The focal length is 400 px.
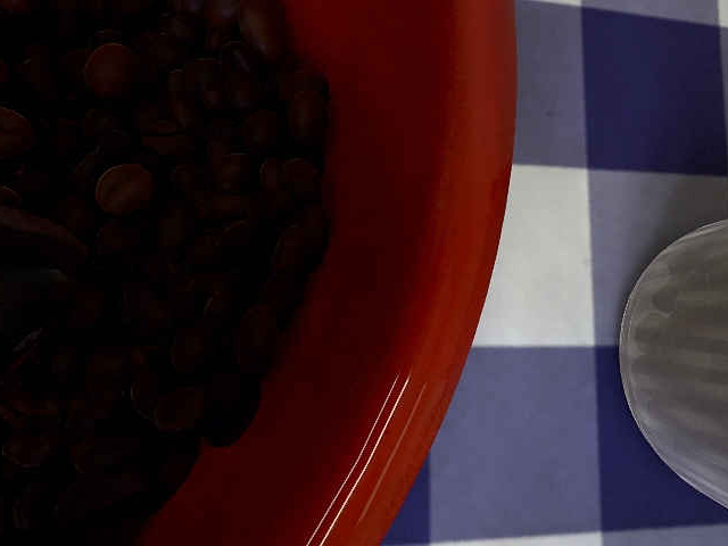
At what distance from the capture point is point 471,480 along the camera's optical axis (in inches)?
3.56

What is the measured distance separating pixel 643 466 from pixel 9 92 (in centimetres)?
15.3

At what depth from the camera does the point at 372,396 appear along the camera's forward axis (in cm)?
3.5

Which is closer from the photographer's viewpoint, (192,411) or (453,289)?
(453,289)

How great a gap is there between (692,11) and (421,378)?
5.35 inches

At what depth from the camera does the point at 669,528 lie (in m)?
0.096

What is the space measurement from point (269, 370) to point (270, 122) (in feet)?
0.133

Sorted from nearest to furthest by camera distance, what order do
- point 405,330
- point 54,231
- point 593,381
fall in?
point 405,330 → point 54,231 → point 593,381

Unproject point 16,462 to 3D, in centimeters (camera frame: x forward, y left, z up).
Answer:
(6.3, 5.3, -2.9)

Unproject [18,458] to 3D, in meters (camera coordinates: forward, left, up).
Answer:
(0.062, 0.052, -0.028)

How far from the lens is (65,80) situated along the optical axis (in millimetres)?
73

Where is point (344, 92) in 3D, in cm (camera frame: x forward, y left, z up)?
(6.3, 0.3, 2.8)

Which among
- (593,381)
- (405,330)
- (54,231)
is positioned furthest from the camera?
(593,381)

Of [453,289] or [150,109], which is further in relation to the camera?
[150,109]

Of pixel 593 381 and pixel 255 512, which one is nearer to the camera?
pixel 255 512

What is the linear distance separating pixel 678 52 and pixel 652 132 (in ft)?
0.079

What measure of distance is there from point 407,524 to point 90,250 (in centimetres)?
8.3

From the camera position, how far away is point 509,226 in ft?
0.315

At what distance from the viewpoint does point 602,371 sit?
3.79 inches

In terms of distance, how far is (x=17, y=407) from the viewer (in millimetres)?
66

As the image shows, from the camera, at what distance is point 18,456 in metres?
0.062

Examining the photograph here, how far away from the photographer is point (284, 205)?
0.210 feet
